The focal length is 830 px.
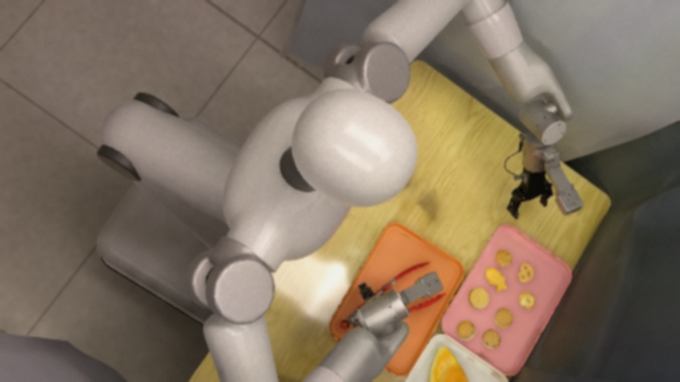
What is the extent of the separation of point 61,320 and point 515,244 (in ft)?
4.42

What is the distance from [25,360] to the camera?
1242mm

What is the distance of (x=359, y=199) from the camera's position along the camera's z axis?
1.14m

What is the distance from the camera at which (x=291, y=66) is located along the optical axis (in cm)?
272.7

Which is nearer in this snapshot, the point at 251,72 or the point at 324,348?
the point at 324,348

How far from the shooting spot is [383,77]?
1411mm

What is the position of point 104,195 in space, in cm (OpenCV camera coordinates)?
(-72.0, 1.4, 253.3)

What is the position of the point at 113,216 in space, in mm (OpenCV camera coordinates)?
(-618, 71, 2264)

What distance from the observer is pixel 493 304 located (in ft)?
6.31

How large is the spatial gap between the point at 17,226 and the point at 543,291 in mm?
1533

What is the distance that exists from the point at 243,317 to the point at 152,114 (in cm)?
64.0

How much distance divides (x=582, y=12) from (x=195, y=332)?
1.52m

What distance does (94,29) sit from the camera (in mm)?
2627

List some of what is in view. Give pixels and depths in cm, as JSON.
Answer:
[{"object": "pink tray", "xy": [506, 361], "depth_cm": 190.3}]

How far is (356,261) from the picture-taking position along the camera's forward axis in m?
1.89

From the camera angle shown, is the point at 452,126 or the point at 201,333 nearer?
the point at 452,126

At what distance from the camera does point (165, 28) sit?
2671mm

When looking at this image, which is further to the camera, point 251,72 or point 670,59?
point 251,72
